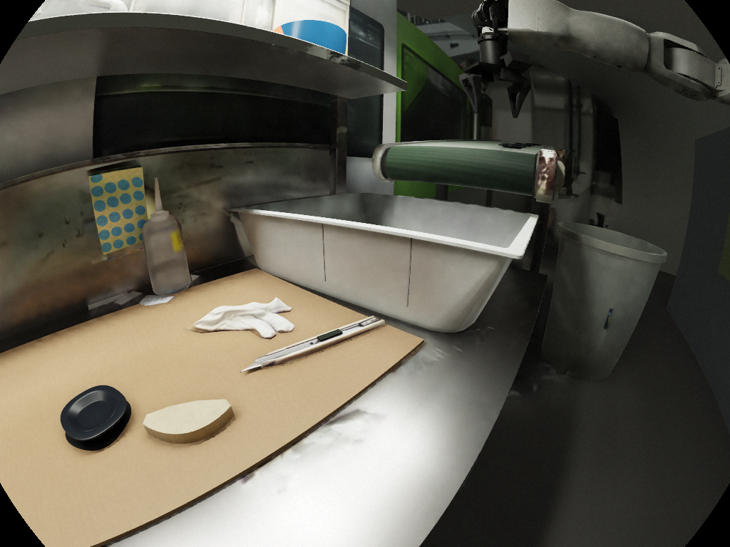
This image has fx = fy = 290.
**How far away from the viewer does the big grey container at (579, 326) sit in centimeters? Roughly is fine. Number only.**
112

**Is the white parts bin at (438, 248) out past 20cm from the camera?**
Yep.

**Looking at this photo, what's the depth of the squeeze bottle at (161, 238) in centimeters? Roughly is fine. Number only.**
34

